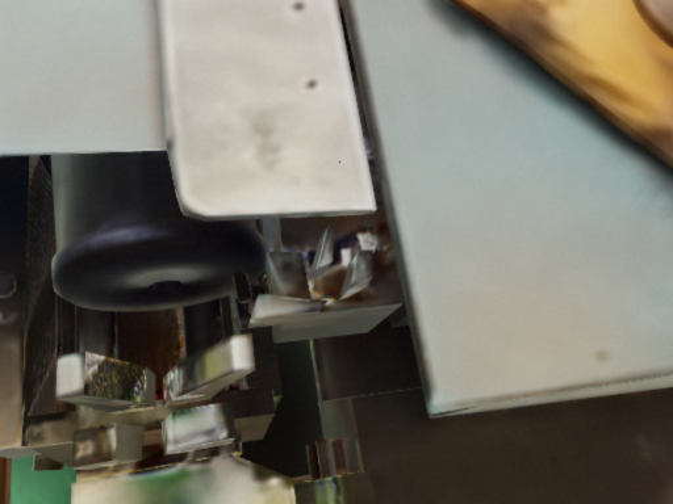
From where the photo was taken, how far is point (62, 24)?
19.6 centimetres

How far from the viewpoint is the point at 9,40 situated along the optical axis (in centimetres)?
19.0

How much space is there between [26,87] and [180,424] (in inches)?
4.76

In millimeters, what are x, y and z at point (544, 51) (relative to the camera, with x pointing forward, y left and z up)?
(219, -79, 76)

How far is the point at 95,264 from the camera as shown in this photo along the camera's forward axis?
19.0 cm

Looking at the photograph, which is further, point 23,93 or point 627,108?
point 627,108

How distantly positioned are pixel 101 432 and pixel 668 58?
25.4 cm

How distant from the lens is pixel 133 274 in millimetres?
202

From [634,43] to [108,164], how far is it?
0.676ft

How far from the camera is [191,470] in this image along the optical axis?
0.208 metres

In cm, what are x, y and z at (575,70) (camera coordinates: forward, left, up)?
(21.9, -9.1, 6.9)

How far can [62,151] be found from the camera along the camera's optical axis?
0.180m

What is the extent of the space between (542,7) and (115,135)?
0.550 feet

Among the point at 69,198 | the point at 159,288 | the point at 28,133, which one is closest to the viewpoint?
the point at 28,133

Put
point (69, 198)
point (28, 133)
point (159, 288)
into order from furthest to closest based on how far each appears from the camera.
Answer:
point (159, 288)
point (69, 198)
point (28, 133)

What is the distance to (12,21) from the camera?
0.633ft

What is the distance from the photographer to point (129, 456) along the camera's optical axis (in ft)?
0.647

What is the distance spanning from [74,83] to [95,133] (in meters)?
0.020

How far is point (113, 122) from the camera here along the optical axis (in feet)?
0.613

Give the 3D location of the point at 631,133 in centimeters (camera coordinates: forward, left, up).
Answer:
(21.8, -11.2, 4.5)

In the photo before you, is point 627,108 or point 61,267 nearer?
point 61,267

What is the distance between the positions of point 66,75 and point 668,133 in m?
0.217

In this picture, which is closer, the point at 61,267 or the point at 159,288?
the point at 61,267
